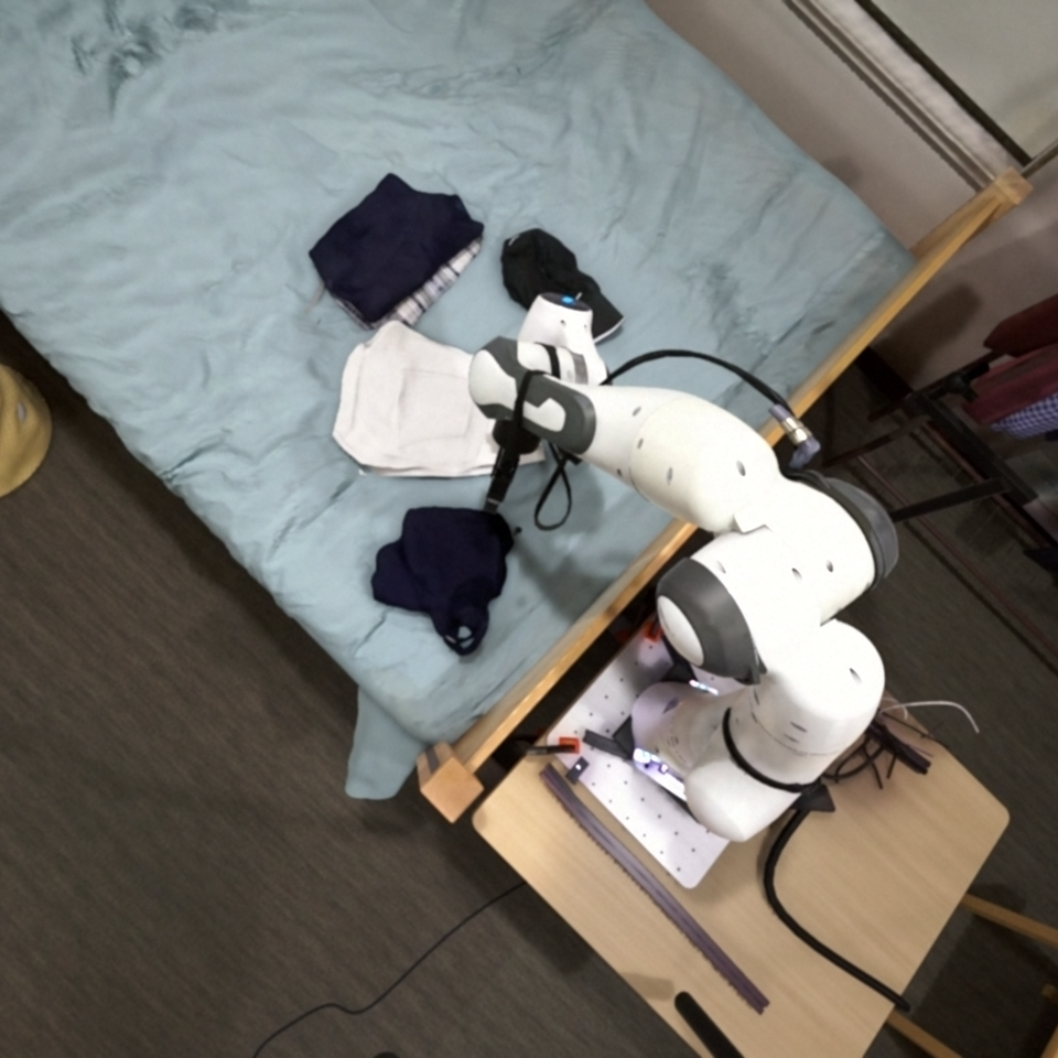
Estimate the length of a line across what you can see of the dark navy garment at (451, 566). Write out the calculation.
Actual span ~ 19.8 cm
Edges: (401, 533), (498, 597)
Span in the image = sqrt((498 - 401)**2 + (597 - 533)**2) = 116 px
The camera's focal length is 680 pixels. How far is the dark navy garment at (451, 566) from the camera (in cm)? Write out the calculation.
Distance from the camera = focal length * actual span / span in the image = 680 * 19.8 / 116 = 116.1 cm
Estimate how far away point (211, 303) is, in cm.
118.9
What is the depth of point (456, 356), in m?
1.261
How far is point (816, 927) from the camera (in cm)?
117.7
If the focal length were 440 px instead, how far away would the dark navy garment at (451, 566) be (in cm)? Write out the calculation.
Distance from the camera = focal length * actual span / span in the image = 440 * 19.8 / 116 = 75.1 cm
